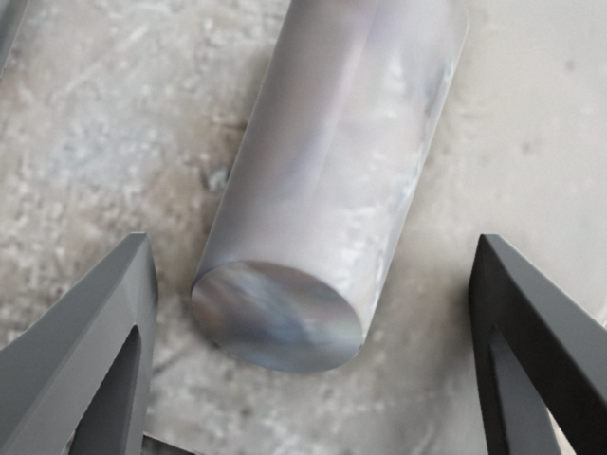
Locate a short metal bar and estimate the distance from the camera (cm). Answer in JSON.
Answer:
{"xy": [327, 184], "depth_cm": 10.1}

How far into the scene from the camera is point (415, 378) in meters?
0.12

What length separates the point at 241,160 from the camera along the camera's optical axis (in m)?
0.11

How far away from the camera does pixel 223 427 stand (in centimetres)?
12.4

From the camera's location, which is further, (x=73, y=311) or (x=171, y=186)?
(x=171, y=186)

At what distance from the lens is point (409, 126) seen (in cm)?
10.5

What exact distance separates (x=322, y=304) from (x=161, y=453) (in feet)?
0.19

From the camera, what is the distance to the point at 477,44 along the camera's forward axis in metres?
0.13

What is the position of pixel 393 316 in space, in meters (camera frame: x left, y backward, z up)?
(-0.015, -0.124, -0.015)

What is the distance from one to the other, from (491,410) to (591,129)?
52 millimetres

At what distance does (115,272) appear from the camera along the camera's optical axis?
10.0 cm

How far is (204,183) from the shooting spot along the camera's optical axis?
0.417 ft

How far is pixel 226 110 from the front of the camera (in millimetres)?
128

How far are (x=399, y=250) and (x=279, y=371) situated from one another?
0.095 feet

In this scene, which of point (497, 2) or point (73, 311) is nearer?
point (73, 311)

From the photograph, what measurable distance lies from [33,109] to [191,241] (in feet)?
0.12

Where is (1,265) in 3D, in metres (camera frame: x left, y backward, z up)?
(0.053, -0.127, -0.007)
